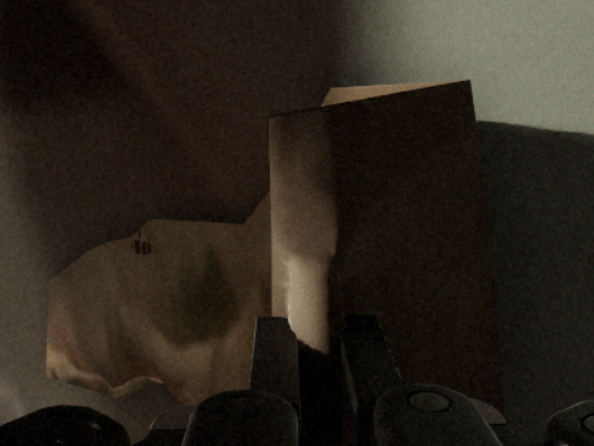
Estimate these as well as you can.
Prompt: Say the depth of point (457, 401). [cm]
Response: roughly 8.9 cm

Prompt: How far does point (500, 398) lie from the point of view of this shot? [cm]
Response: roughly 17.0 cm

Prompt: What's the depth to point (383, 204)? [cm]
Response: roughly 14.3 cm

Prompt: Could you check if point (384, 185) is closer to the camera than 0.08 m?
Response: no

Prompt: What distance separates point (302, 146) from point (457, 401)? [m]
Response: roughly 0.061 m

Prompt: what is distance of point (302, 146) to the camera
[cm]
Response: roughly 13.8 cm

